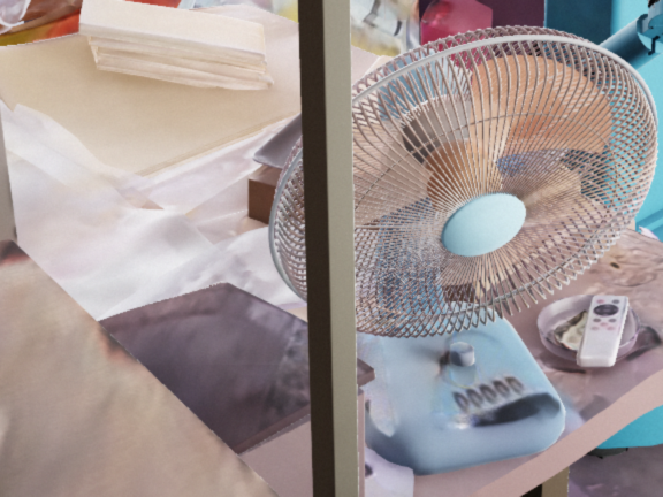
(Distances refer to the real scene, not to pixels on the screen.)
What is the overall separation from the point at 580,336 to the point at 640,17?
1.310 ft

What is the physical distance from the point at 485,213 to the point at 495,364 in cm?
29.3

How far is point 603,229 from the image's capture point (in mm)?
2363

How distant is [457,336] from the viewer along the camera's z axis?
2.540 metres

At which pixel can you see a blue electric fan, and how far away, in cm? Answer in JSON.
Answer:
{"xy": [443, 394], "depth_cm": 245.1}

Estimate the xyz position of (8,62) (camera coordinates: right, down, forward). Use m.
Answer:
(-0.448, -0.258, 3.083)

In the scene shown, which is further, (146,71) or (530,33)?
(146,71)

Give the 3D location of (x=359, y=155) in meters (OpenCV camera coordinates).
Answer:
(0.027, -0.090, 2.160)

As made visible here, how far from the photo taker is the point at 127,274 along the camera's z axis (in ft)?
8.910

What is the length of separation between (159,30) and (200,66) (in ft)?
0.275

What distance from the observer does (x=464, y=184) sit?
7.480 ft

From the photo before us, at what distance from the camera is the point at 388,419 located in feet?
7.944

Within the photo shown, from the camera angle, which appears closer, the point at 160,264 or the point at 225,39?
the point at 160,264

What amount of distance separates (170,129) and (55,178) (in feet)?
0.644

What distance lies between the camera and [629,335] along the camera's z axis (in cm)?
263.7

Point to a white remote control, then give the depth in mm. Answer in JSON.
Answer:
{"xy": [594, 341], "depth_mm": 2578}

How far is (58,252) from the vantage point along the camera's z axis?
276.5 centimetres

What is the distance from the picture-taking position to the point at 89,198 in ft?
9.374

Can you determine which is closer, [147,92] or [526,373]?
[526,373]
